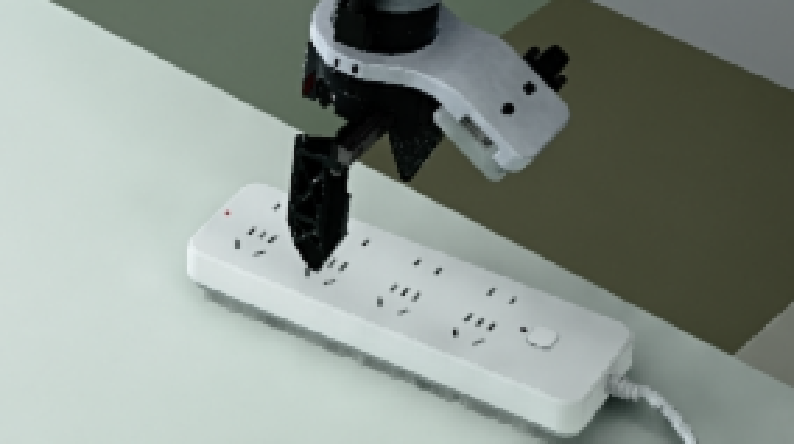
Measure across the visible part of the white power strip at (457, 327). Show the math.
Physical size ≈ 22.7 cm
Opposite edges: (201, 227), (639, 398)
Size in pixels = √((639 - 201)² + (398 - 227)²) = 470 px
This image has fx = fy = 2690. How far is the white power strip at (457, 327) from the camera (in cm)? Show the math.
Depth = focal length × physical size / size in pixels = 2690 × 22.7 / 470 = 129.9 cm
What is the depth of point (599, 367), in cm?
124.0
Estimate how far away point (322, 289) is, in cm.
128.8
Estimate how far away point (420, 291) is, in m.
1.287
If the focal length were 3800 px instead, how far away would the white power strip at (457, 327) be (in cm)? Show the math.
Depth = focal length × physical size / size in pixels = 3800 × 22.7 / 470 = 183.5 cm
